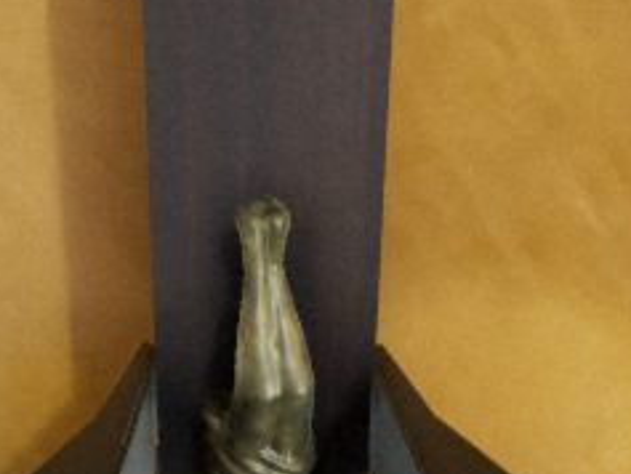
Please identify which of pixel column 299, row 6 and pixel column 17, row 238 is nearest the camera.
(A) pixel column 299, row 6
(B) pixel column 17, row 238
A

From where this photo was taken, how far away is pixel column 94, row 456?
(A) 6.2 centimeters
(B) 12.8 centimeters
B

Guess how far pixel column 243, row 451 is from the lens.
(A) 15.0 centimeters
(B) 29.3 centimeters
A

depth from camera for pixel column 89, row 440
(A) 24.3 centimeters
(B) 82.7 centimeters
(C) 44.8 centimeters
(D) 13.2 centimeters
D

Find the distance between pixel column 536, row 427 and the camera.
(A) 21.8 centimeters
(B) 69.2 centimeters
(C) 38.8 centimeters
A

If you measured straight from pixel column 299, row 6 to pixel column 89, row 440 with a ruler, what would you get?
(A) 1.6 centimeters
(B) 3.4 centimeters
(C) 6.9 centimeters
C

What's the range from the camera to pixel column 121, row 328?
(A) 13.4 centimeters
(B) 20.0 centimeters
B

